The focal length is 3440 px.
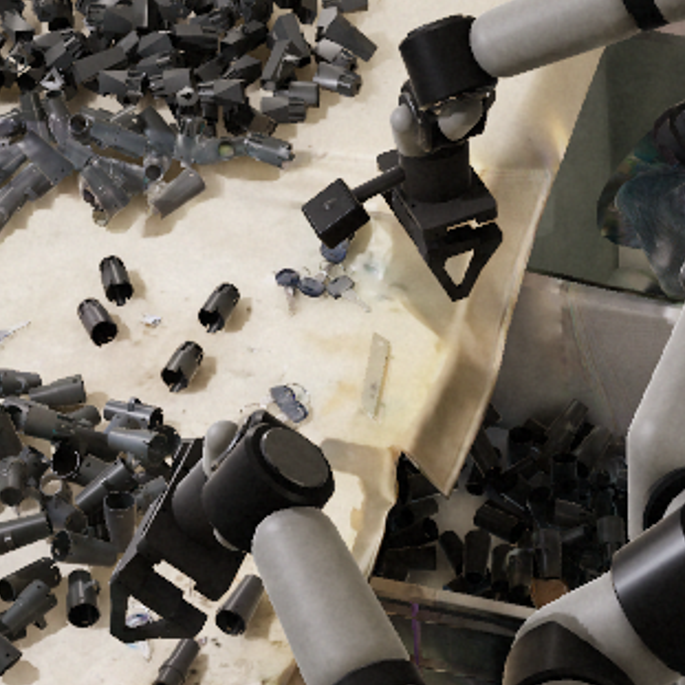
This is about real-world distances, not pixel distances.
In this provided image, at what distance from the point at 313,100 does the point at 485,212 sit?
40.7 cm

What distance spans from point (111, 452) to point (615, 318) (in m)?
0.619

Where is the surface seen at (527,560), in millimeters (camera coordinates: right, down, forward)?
(164, 193, 3049)

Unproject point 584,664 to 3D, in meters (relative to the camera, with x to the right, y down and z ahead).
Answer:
(0.149, 0.198, 2.113)

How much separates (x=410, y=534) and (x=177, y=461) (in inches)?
34.29

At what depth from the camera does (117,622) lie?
2243 millimetres

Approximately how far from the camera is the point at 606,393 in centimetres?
319.3

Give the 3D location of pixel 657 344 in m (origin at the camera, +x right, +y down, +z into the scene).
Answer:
(0.287, 0.002, 3.129)

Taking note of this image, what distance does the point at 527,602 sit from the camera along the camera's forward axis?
306.5 centimetres

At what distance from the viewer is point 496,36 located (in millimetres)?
2565

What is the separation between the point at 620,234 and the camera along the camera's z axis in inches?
131.93

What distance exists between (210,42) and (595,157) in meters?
0.553

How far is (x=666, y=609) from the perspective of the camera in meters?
2.097

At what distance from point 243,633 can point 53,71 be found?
720 mm

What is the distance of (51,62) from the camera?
3121mm

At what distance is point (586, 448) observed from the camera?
318.4 centimetres

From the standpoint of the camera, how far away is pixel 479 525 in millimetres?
3125
